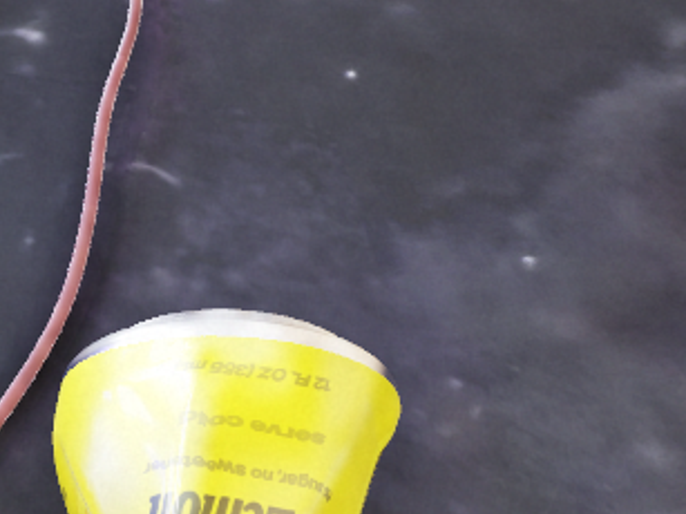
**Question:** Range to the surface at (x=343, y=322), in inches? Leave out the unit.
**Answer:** 9.6

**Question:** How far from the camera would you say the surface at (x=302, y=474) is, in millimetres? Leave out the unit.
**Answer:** 149

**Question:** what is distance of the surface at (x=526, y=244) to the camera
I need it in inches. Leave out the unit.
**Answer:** 10.6

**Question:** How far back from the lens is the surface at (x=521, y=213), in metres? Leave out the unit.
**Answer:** 0.275

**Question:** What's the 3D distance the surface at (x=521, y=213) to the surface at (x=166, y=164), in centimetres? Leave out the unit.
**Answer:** 10.2

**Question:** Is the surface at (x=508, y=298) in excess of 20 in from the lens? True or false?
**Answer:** false

